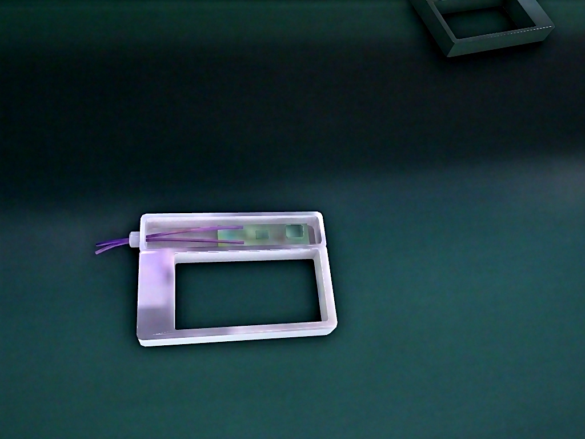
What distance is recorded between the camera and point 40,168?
24.3cm

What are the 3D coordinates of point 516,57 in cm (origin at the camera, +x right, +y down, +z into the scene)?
(15.5, -11.2, 34.1)

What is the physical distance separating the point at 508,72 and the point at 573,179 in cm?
8.6

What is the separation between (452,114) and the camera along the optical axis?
1.006 feet

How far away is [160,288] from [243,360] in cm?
4.8

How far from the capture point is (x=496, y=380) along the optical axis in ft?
0.770

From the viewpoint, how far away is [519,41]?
0.340m

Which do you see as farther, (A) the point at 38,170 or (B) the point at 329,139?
(B) the point at 329,139

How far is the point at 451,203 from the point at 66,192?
7.96 inches

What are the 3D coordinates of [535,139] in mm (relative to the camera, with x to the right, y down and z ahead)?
(152, -50, 309)

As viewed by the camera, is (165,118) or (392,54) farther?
(392,54)

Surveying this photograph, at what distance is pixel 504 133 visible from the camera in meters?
0.307

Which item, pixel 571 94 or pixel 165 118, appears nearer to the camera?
pixel 165 118

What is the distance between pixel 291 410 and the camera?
0.213 meters

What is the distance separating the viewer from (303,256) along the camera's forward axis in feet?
0.788

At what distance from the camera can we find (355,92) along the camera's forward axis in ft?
0.986

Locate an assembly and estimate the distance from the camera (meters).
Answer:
(163, 243), 0.233 meters

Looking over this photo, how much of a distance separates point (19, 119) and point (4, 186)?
4.0 cm
